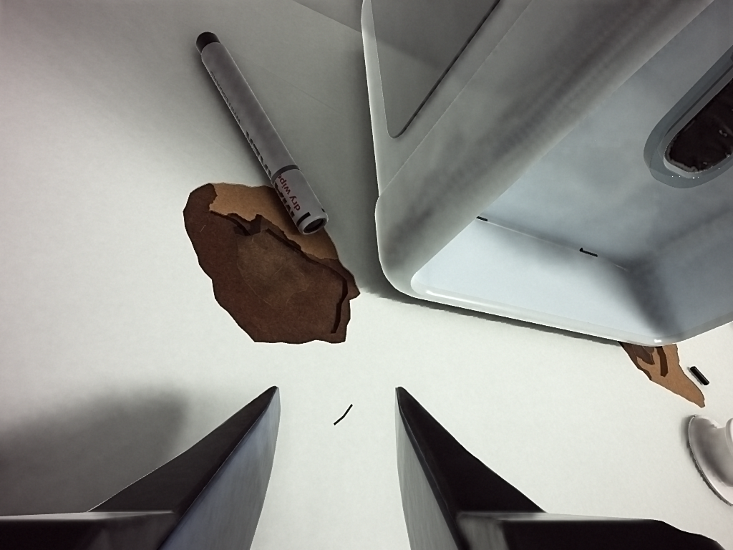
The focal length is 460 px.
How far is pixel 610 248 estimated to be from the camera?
1.046 ft

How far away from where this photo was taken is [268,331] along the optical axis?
8.17 inches

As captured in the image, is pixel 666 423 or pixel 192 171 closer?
pixel 192 171

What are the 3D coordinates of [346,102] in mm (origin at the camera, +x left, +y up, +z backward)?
(13, 118, -318)

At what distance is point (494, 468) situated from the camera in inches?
8.79

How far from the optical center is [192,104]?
0.817 ft

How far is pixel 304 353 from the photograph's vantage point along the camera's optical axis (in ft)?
0.676

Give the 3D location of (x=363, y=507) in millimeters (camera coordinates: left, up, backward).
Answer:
(1, -92, -184)

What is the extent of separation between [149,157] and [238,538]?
0.589 ft

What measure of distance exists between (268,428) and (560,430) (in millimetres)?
197

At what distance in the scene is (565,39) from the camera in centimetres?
14.0

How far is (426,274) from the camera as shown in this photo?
237mm

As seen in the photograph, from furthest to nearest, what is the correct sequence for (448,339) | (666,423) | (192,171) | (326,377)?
(666,423)
(448,339)
(192,171)
(326,377)

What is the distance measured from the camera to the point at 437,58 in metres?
0.213

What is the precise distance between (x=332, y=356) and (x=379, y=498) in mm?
62

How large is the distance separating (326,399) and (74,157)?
0.496ft
